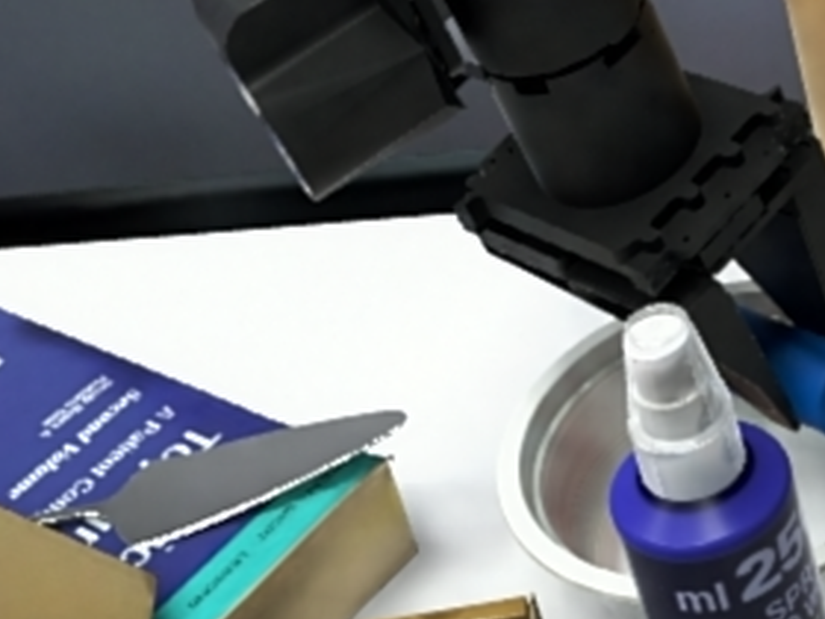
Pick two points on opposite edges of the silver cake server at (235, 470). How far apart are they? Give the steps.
True size ≈ 11.4 cm
Opposite edges: (106, 520), (399, 409)
Size in pixels = √((399 − 106)² + (520 − 409)²) = 313 px
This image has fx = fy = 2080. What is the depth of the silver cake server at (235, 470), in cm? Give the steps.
Distance from the camera = focal length × true size ÷ size in pixels = 2080 × 11.4 ÷ 313 = 75.8 cm
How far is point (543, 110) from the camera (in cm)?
62.7
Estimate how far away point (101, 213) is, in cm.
243.5
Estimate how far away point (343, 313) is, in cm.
90.7
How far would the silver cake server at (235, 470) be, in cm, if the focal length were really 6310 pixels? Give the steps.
Distance from the camera = focal length × true size ÷ size in pixels = 6310 × 11.4 ÷ 313 = 229.8 cm
